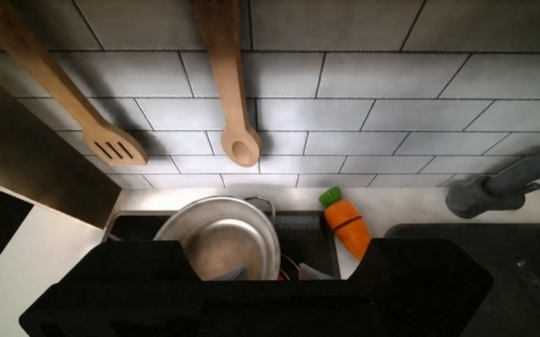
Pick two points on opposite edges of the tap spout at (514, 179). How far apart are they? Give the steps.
True size ~ 2.2 cm
Endpoints: (509, 167), (518, 188)
Apparent size = sqrt((518 - 509)**2 + (188 - 167)**2) = 23 px
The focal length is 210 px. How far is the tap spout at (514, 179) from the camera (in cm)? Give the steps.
Distance = focal length * true size / apparent size = 210 * 2.2 / 23 = 20.1 cm
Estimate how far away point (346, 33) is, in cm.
13.1
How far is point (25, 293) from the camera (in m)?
0.22
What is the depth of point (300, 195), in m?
0.29
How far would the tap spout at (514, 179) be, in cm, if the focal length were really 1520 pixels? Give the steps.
Distance = focal length * true size / apparent size = 1520 * 2.2 / 23 = 145.4 cm
